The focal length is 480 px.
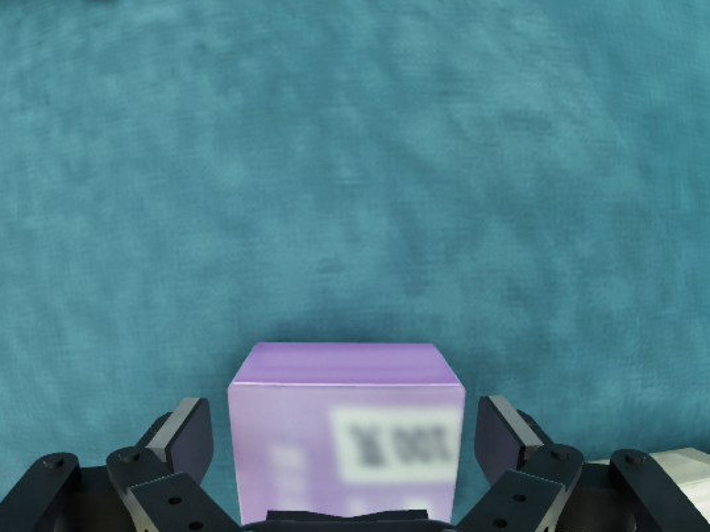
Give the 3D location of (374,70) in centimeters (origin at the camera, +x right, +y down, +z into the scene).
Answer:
(0.8, -7.0, 16.0)

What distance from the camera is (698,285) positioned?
0.172 m

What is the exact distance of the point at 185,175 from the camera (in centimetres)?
16.2

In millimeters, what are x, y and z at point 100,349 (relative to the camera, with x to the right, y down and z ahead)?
(-100, 31, 167)

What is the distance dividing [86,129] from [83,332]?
8.0cm

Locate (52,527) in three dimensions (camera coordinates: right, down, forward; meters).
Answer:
(-0.061, 0.051, 0.071)

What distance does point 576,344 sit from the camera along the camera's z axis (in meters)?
0.173

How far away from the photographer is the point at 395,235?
0.166 m

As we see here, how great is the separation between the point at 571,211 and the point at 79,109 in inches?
7.51

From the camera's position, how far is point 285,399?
0.410 ft

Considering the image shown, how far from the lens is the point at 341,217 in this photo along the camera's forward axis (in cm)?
16.5

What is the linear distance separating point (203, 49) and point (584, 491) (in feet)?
0.594

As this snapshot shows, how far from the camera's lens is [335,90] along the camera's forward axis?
160 millimetres

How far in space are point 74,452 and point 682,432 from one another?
282 millimetres

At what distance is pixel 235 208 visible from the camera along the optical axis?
16.4cm

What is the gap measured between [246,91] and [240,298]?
0.244ft

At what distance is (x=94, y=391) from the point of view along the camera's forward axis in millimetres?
169

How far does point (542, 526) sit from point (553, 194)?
0.128 meters
